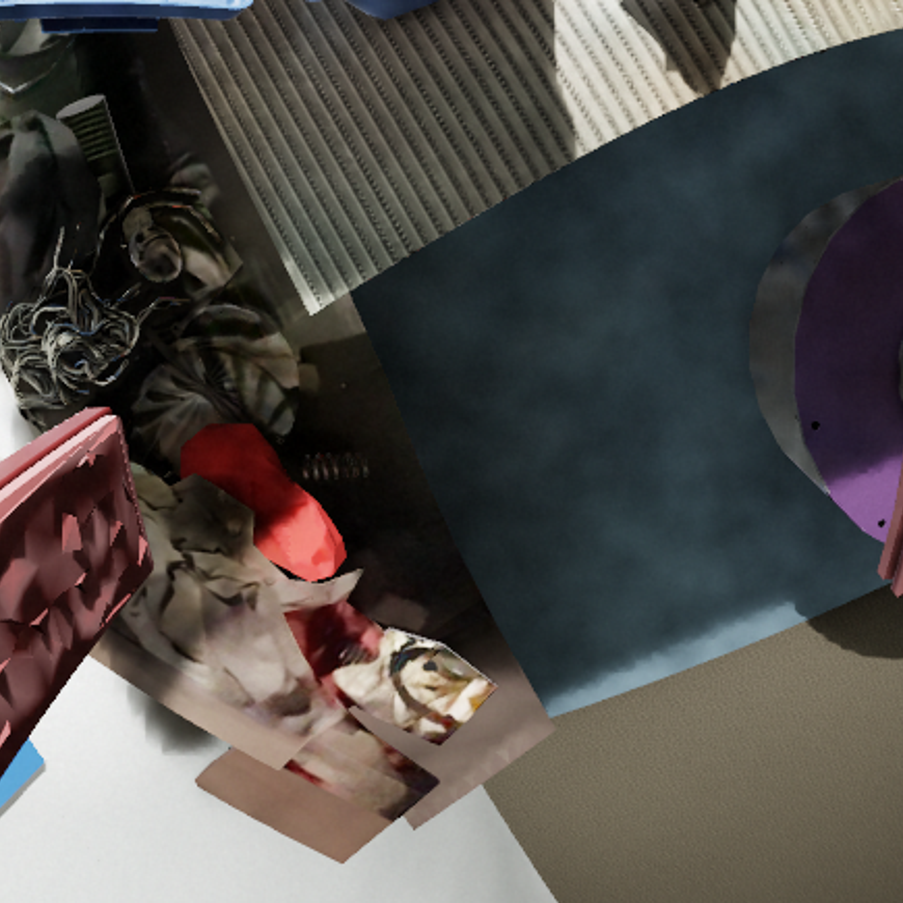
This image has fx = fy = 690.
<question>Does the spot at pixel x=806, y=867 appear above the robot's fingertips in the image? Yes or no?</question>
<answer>No.</answer>
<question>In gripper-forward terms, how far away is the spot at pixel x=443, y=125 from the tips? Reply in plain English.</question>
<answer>Approx. 383 mm.</answer>
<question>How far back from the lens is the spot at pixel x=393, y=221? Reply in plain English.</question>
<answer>411 mm or so.</answer>
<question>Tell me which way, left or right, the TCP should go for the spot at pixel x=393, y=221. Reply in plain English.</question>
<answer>Left, judging by the image.</answer>
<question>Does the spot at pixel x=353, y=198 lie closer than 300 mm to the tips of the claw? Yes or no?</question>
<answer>No</answer>
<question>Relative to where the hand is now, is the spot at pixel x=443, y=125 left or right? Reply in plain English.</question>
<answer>For the spot at pixel x=443, y=125, it's left.</answer>
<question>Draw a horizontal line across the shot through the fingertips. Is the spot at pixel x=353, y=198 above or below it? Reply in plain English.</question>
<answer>The spot at pixel x=353, y=198 appears above the fingertips in the shot.</answer>
